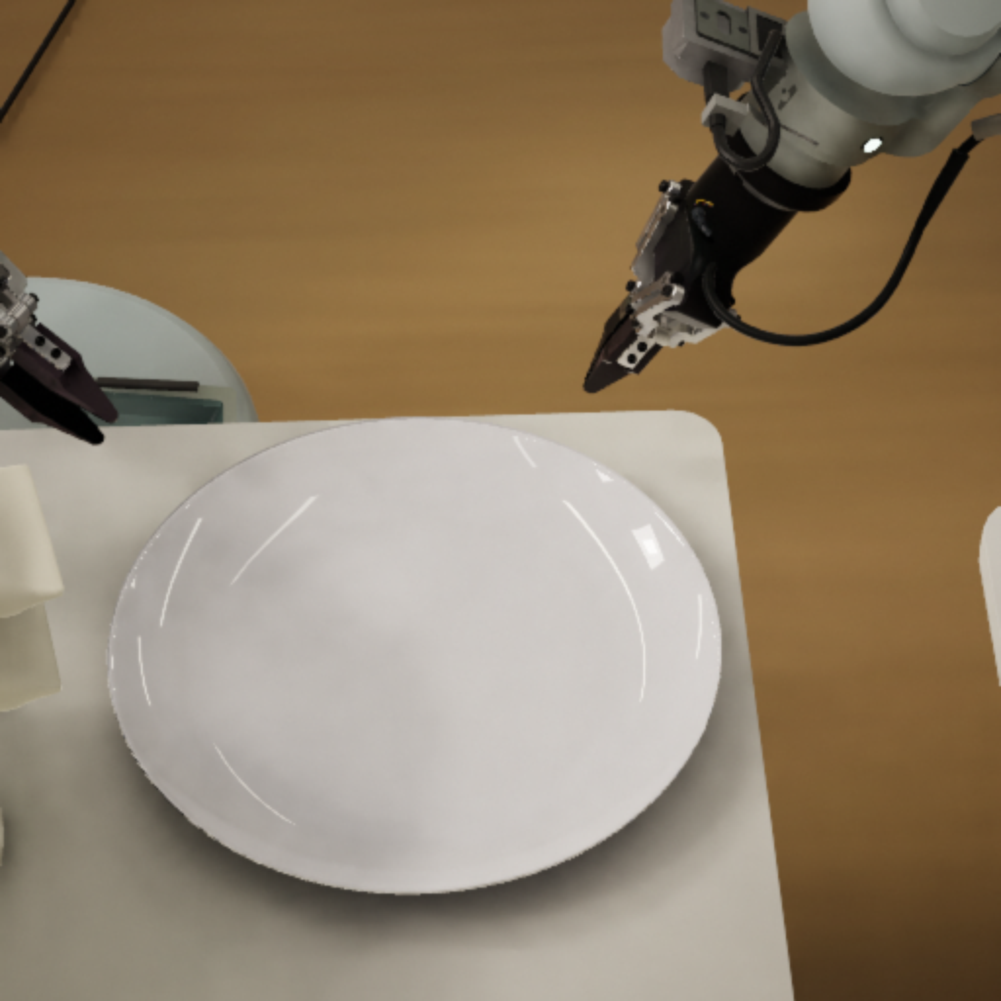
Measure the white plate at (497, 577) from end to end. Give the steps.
Real size ≈ 30.8 cm
Opposite edges: (108, 654), (721, 654)
Size in the image = 721 − 108 = 613 px
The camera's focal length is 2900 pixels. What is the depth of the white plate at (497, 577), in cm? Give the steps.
Distance = focal length × real size / size in the image = 2900 × 30.8 / 613 = 145.7 cm
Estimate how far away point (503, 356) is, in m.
2.675
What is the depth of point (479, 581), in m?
1.514
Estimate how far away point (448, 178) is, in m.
2.841
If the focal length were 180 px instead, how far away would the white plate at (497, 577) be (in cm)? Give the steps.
Distance = focal length × real size / size in the image = 180 × 30.8 / 613 = 9.0 cm
